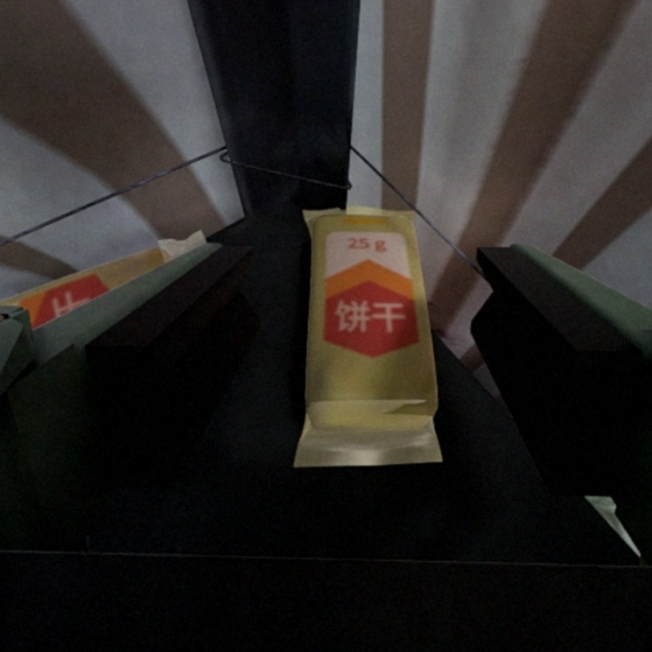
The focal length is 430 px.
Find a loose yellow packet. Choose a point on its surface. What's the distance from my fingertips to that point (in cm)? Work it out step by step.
Where the fingertips would meet: pixel (365, 285), depth ~ 10.3 cm
Loose yellow packet: pixel (356, 359), depth ~ 12.0 cm
Ahead = object depth - fingertip depth = 12.0 - 10.3 = 1.7 cm
Right of the fingertips ~ -0.2 cm
Down from the fingertips ~ 2.1 cm
Straight-line distance = sqrt(ahead**2 + right**2 + down**2) = sqrt(1.7**2 + (-0.2)**2 + 2.1**2) = 2.7 cm
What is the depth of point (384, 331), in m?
0.125
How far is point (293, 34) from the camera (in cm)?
11.9
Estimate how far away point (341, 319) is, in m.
0.126
